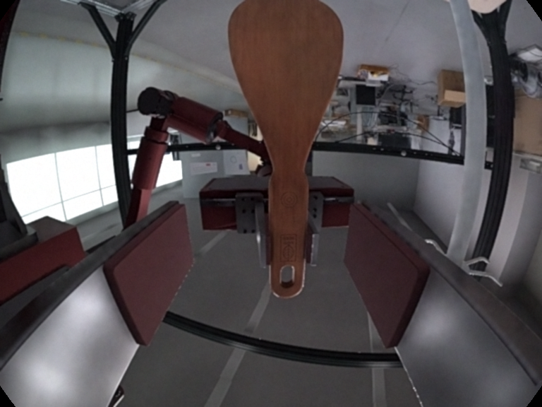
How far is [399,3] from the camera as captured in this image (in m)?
0.843

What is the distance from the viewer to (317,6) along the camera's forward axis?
0.109m

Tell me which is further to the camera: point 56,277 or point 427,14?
point 427,14

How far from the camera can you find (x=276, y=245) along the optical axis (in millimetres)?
148

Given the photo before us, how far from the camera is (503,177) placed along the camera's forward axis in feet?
2.080

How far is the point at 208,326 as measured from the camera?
1411mm

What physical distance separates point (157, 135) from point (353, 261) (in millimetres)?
530

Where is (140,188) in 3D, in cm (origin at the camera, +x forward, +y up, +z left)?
(50.0, 3.8, 32.9)

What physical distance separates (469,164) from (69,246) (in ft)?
1.693

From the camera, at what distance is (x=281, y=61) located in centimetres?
12.1

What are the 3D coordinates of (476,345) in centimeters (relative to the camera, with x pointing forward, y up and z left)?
(1.8, -2.0, -2.9)

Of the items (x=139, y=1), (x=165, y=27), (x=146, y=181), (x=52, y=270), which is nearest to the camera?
(x=52, y=270)

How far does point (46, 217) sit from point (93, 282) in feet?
1.735

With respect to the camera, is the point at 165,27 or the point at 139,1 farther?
the point at 165,27

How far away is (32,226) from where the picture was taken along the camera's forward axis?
258 mm

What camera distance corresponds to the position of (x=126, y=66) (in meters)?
1.030

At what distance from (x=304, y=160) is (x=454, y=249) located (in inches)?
6.14
